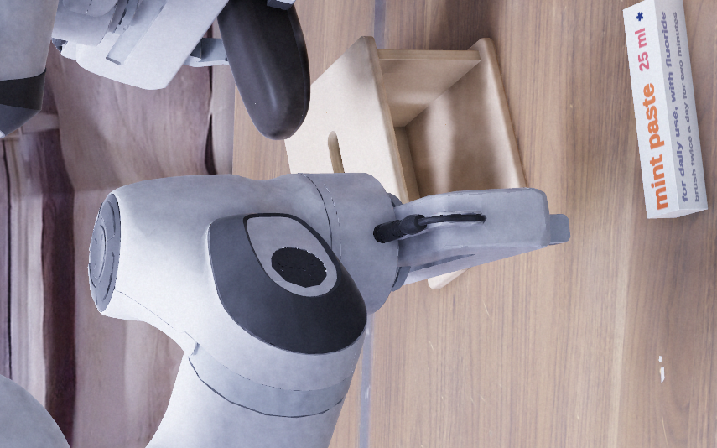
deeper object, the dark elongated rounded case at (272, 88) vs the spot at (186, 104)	the spot at (186, 104)
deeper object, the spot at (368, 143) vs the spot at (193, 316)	the spot at (368, 143)
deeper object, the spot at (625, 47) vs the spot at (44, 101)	the spot at (44, 101)
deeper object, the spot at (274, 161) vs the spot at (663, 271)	the spot at (274, 161)
